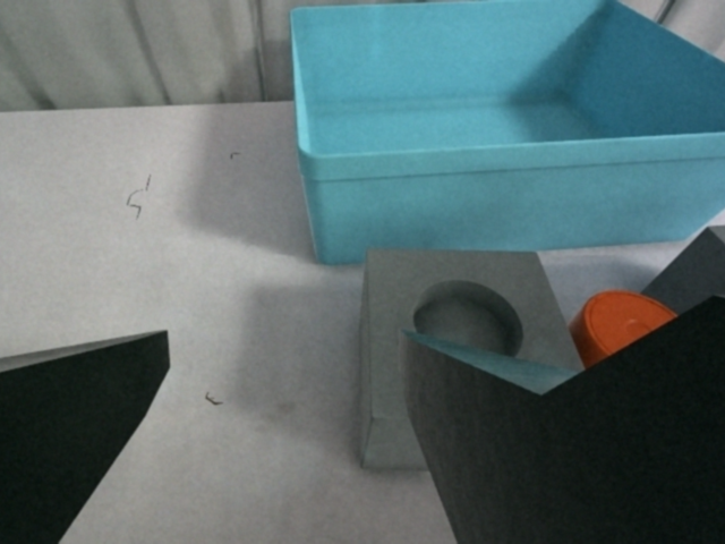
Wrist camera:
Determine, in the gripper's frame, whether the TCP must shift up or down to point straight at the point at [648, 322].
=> down
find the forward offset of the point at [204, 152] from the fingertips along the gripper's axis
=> approximately 325 millimeters
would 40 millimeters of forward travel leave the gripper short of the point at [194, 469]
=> yes
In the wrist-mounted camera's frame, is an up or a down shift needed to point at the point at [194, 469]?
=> down
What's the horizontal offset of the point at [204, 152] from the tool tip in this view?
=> left by 120 millimeters
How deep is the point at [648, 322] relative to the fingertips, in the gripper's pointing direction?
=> approximately 74 millimeters
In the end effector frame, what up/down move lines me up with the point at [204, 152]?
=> up by 92 millimeters
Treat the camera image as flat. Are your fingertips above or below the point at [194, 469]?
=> above
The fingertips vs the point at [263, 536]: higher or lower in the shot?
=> higher
